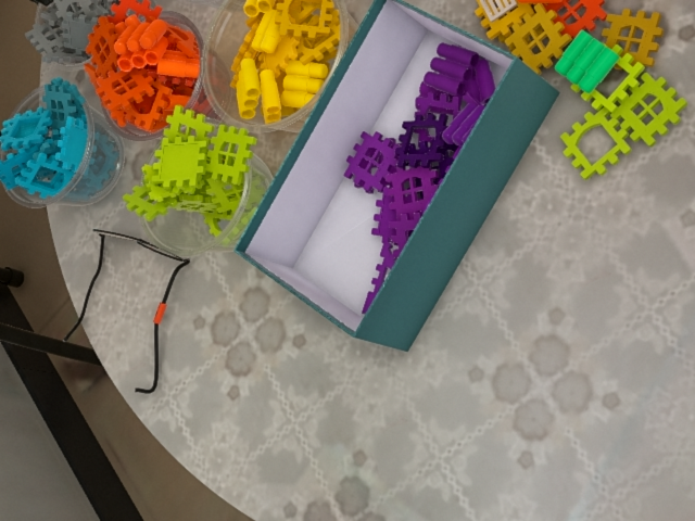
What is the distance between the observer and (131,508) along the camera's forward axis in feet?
7.248

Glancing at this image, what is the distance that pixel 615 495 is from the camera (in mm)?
1005

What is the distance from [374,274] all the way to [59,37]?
0.471m

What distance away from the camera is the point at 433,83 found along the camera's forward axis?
113.8 centimetres

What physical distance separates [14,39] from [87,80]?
130.8 centimetres

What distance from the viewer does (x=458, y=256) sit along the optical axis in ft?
3.659

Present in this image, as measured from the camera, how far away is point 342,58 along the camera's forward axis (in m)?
1.118

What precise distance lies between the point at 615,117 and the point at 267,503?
1.632ft

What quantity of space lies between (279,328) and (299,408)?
3.39 inches

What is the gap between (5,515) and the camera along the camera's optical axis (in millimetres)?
1945

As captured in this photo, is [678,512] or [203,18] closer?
[678,512]

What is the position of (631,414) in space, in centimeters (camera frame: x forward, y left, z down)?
(101.1, -23.9, 12.9)

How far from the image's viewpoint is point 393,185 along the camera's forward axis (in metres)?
1.151

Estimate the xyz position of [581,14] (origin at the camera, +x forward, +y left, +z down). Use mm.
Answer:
(1108, -215, -226)

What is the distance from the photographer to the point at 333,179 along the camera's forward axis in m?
1.197

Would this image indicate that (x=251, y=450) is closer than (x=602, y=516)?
No
